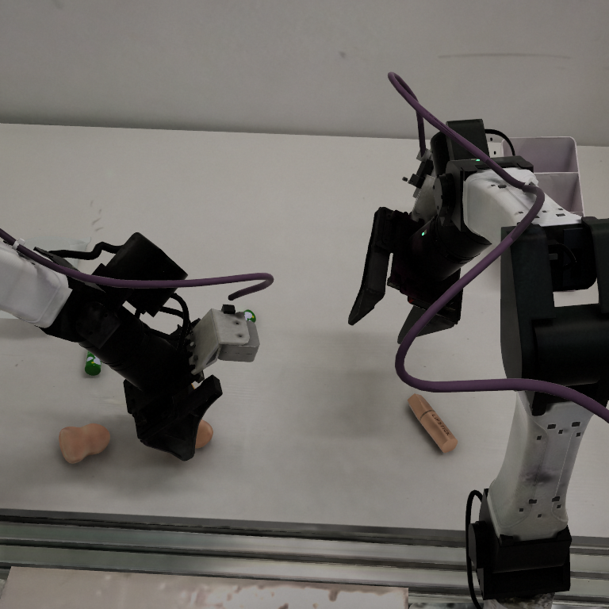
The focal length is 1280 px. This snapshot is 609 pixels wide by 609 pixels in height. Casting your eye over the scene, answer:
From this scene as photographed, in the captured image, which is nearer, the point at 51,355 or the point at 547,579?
the point at 547,579

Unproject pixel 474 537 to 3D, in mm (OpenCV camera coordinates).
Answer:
(155, 212, 1162)

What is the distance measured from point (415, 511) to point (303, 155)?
0.649 m

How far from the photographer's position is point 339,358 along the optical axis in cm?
153.1

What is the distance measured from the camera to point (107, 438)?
1408mm

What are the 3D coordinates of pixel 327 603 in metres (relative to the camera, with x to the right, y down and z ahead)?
(0.023, 0.298, 1.272)

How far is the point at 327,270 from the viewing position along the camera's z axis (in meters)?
1.647

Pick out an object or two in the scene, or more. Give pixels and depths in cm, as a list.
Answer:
- beige makeup sponge (70, 449): 138.2 cm
- brown copper lipstick tube (423, 404): 144.6 cm

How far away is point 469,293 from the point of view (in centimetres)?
161.6

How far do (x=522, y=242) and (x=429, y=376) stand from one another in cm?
56.4

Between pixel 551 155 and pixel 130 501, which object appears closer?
pixel 130 501

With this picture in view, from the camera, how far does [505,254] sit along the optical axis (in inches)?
38.34

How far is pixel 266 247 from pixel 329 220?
103 millimetres

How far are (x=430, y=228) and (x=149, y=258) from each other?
0.921ft

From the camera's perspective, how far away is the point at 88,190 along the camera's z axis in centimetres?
176.9

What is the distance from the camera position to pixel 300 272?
1.645m

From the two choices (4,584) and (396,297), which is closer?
(4,584)

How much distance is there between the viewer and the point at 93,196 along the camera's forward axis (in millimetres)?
1760
